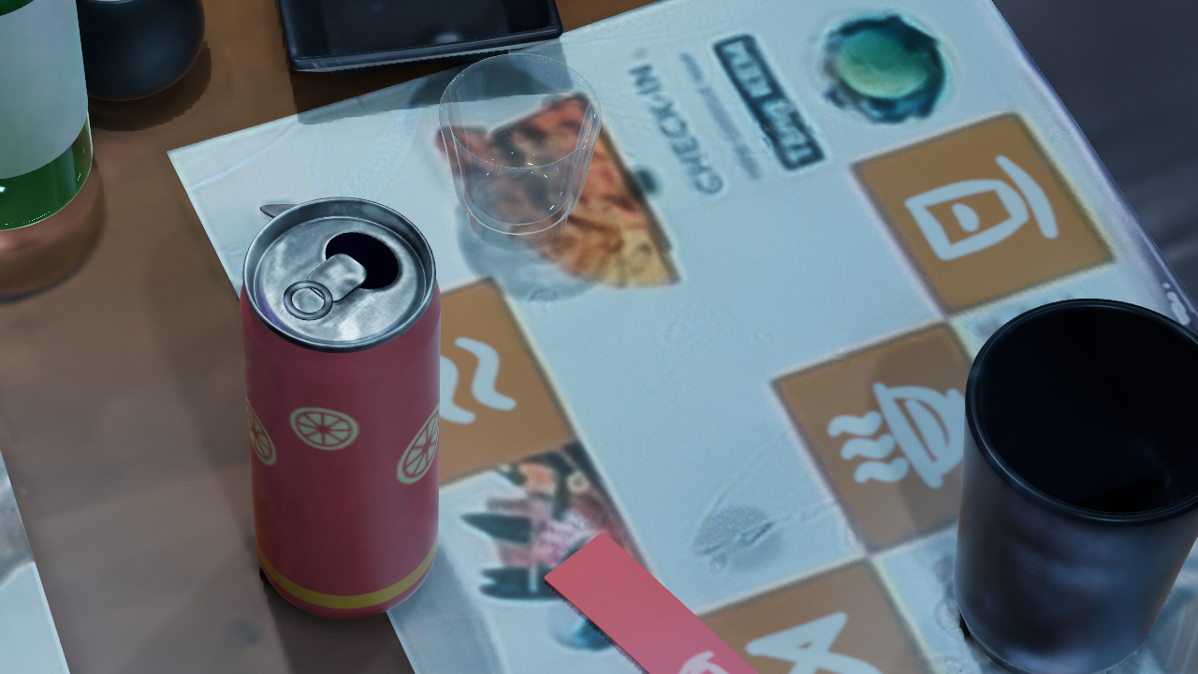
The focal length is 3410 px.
Input: Find the distance between the red chopstick sleeve and the camera. Answer in centimetres. Tell me briefly.
Output: The range from the camera to the red chopstick sleeve is 107.4 cm.
Input: Find the distance between the shot glass near (518, 190) and the camera. Answer in centimetres. Tell me briefly.
Output: The range from the camera to the shot glass near (518, 190) is 111.5 cm.
Input: Find the distance between the red can near (317, 337) and the camera. Answer in centimetres. Tell me briefly.
Output: The range from the camera to the red can near (317, 337) is 95.2 cm.
Input: Determine the physical width of the red can near (317, 337). Answer in centimetres. Tell me briefly.
Output: The red can near (317, 337) has a width of 5.6 cm.
